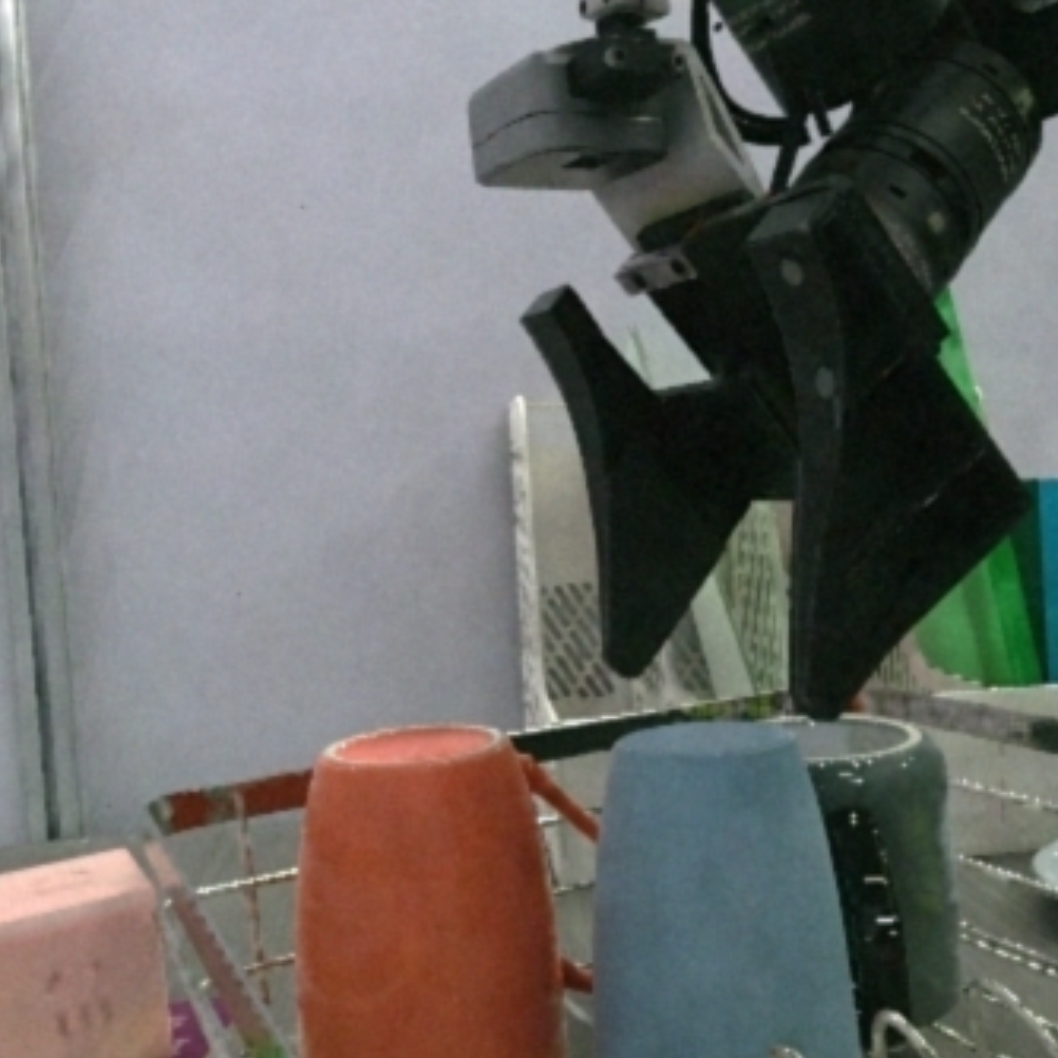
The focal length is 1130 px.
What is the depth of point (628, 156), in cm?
29.3
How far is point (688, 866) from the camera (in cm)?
29.5
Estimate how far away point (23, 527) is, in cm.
76.1
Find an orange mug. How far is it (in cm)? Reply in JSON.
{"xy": [429, 926], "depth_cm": 31.5}
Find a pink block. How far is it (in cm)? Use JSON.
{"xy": [55, 999], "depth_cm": 34.6}
